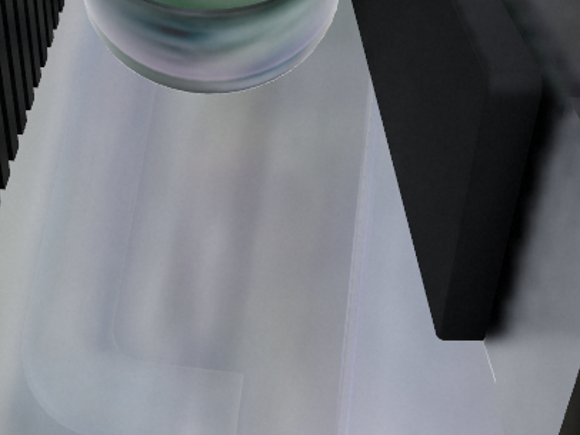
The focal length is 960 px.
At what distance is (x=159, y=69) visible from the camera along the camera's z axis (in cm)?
11.3

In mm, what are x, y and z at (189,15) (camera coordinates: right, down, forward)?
(-11, -21, 100)

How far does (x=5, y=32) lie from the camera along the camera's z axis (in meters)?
0.077

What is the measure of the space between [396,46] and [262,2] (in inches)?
0.96

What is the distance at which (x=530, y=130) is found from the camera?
55mm

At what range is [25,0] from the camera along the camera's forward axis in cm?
8.5

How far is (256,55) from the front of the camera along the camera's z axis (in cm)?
11.0

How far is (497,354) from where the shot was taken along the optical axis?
0.203 ft

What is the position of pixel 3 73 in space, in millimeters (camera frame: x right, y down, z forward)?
(-23, -11, 76)

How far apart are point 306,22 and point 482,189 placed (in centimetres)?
5.7

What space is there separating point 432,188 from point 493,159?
0.036 feet

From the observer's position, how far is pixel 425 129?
2.74 inches

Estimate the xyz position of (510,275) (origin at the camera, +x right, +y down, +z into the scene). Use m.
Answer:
(0.013, 0.003, 0.059)

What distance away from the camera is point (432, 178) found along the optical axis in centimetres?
6.7

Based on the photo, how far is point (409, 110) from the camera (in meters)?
0.075
